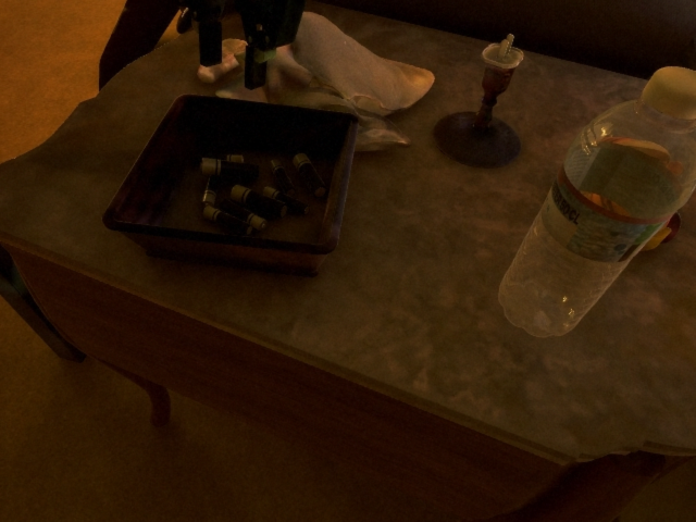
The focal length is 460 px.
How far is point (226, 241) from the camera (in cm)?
32.4
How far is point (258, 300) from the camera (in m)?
0.355
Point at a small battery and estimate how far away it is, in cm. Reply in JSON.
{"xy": [296, 204], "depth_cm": 39.9}
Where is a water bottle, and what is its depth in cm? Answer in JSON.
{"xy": [604, 182], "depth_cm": 23.7}
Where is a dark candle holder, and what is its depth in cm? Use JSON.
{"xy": [471, 145], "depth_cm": 47.3}
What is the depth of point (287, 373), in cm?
39.2
